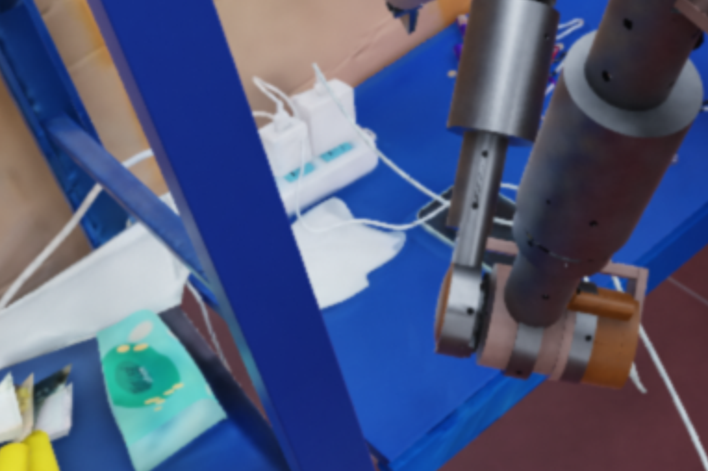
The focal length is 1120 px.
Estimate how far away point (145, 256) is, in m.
1.031
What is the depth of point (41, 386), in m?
0.980
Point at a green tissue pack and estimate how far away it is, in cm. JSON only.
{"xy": [169, 384], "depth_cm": 92.6}
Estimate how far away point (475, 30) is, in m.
0.725
